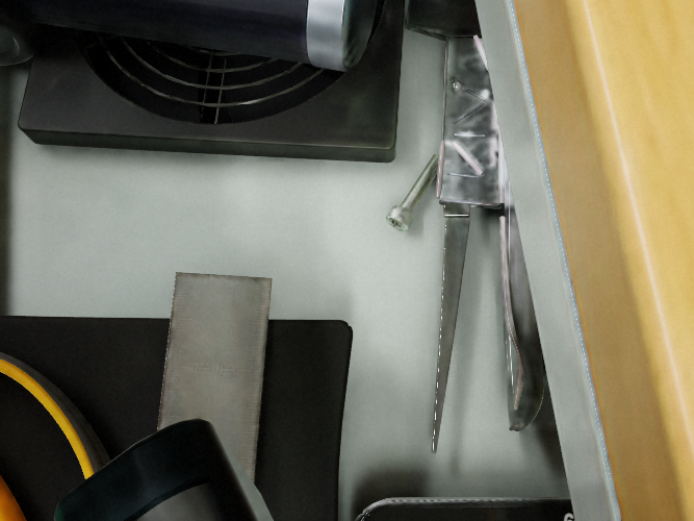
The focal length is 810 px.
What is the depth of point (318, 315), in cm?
26.1
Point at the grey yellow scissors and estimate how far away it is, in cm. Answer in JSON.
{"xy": [83, 440], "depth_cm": 19.9}
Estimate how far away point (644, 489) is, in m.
0.117
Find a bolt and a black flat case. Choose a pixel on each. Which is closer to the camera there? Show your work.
Bolt: pixel (402, 217), depth ≈ 26.2 cm
Black flat case: pixel (294, 457), depth ≈ 21.3 cm
Comparison: 21.3 < 26.2
Answer: black flat case
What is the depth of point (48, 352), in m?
0.214
